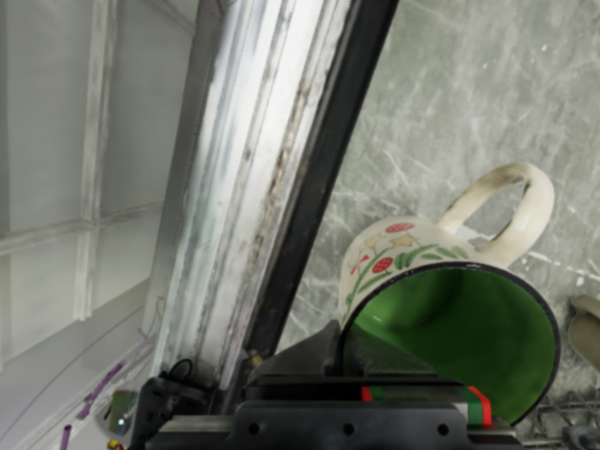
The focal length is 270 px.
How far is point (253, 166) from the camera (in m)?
0.236
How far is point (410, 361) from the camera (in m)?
0.084
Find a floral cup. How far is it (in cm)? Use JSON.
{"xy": [455, 321], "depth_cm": 20.9}
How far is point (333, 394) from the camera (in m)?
0.072
